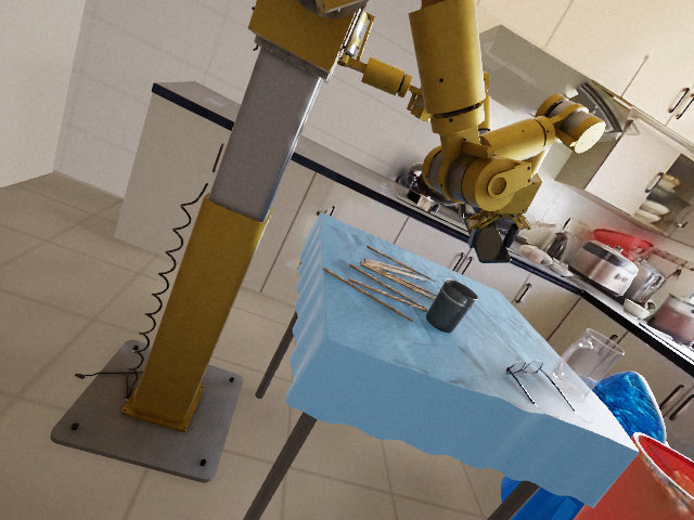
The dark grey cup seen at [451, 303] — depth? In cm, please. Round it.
83 centimeters
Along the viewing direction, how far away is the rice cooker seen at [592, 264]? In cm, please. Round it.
219 centimeters
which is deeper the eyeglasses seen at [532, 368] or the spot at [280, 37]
the eyeglasses seen at [532, 368]
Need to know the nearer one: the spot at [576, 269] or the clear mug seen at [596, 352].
the clear mug seen at [596, 352]
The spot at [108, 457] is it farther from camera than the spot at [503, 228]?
no
